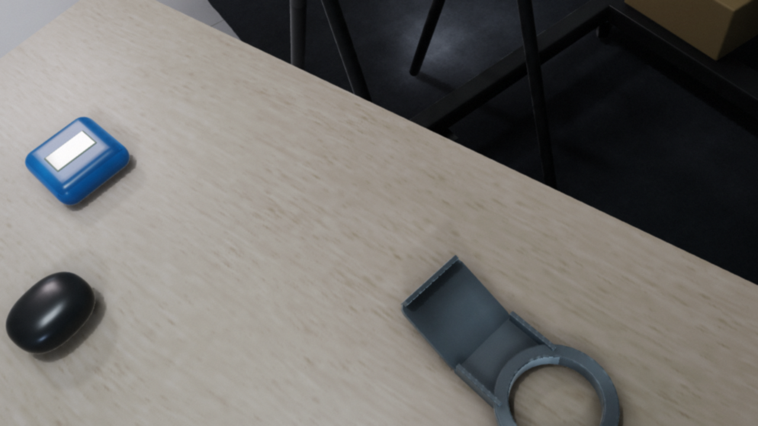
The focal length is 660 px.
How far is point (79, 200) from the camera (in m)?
0.493
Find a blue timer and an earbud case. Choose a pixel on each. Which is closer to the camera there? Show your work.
Blue timer: pixel (71, 152), depth: about 50.1 cm
Earbud case: pixel (45, 326), depth: about 41.2 cm
Comparison: 41.2 < 50.1
Answer: earbud case
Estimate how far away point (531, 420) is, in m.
0.364
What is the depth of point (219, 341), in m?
0.418
